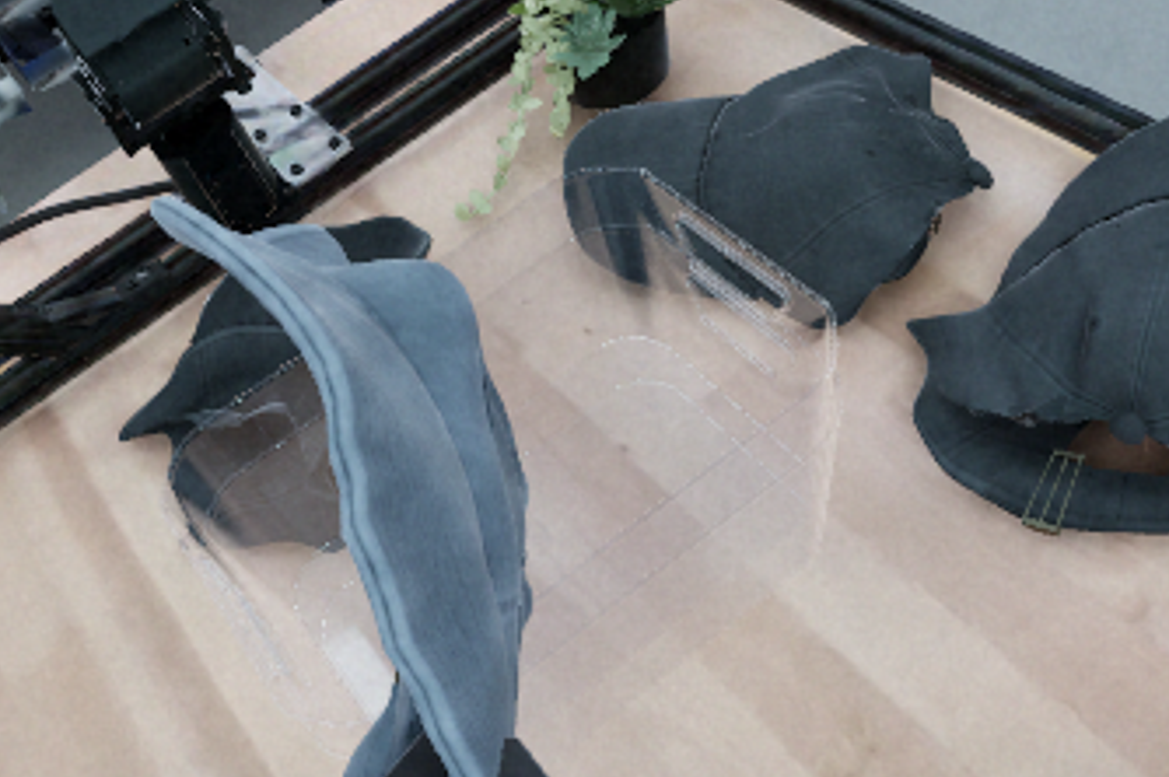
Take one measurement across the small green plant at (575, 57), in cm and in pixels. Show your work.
True size ~ 9.2 cm
Edges: (518, 26), (646, 97)
Size in the image = sqrt((646 - 518)**2 + (97 - 26)**2) = 146 px
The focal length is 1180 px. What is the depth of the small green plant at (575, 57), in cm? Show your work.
Depth = focal length * true size / size in the image = 1180 * 9.2 / 146 = 74.4 cm
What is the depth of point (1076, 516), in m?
0.513
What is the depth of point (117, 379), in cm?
73.8
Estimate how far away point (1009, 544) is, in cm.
52.2
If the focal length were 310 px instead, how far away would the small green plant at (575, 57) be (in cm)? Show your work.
Depth = focal length * true size / size in the image = 310 * 9.2 / 146 = 19.5 cm
